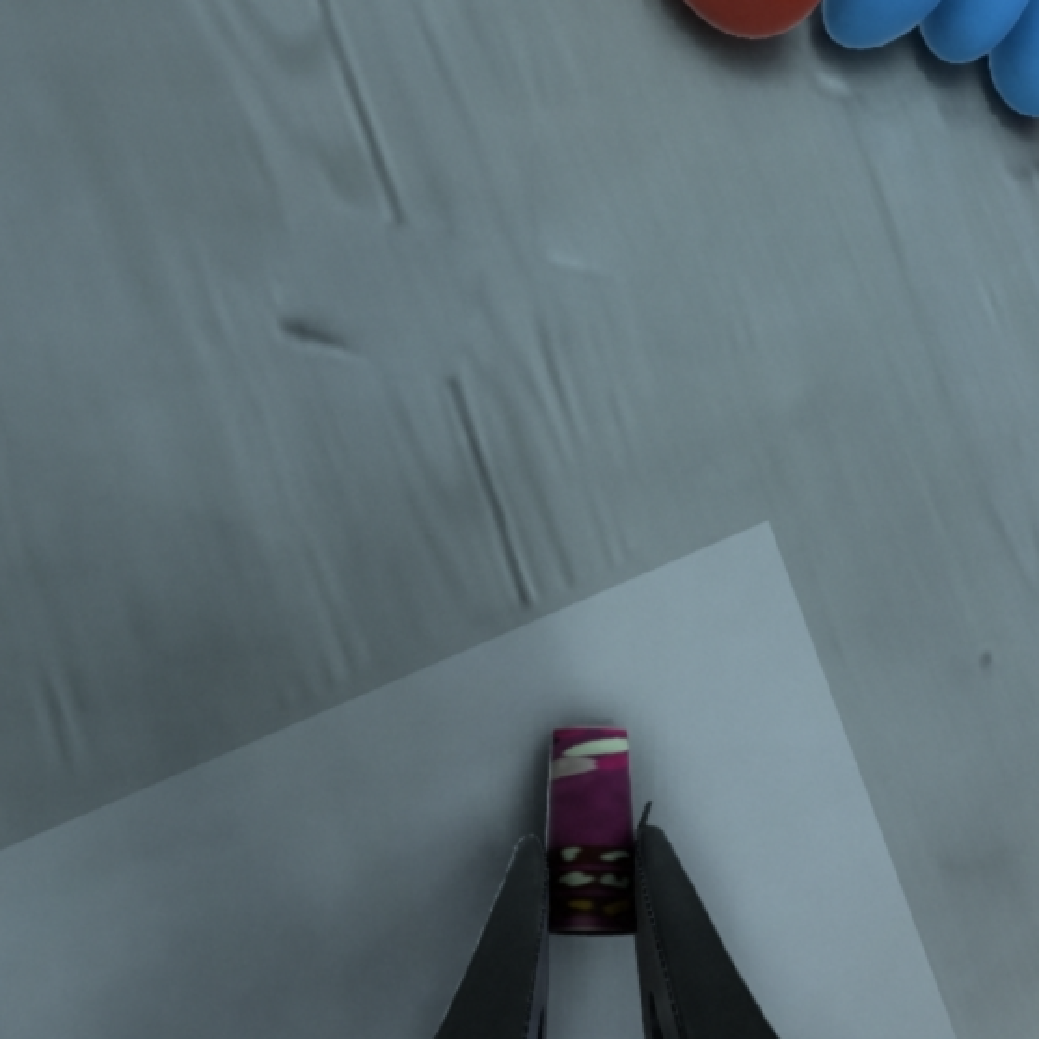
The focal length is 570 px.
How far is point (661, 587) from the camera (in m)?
0.119
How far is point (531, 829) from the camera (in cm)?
10.5
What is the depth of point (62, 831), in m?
0.086
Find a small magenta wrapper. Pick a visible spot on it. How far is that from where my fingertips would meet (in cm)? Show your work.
Where the fingertips would meet: at (590, 857), depth ≈ 9.0 cm
Small magenta wrapper: at (598, 877), depth ≈ 8.2 cm
Forward = object depth - fingertip depth = 8.2 - 9.0 = -0.8 cm
Right of the fingertips ≈ 0.1 cm
Down from the fingertips ≈ -0.2 cm
Total distance = sqrt(forward^2 + right^2 + down^2) = sqrt((-0.8)^2 + 0.1^2 + (-0.2)^2) = 0.8 cm
